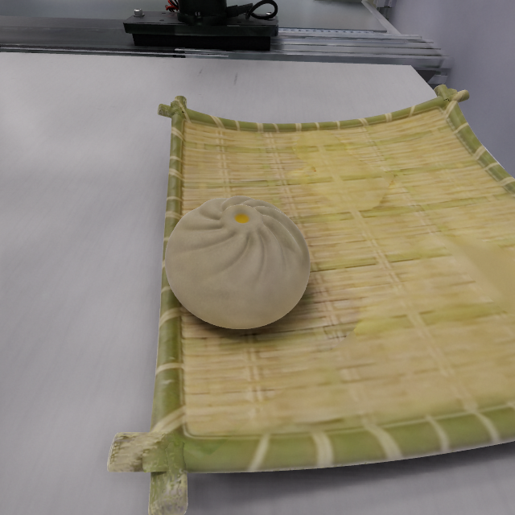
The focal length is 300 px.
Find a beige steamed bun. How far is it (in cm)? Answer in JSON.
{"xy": [237, 249], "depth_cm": 10.2}
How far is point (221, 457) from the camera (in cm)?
7.7
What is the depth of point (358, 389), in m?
0.104
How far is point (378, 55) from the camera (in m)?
0.392
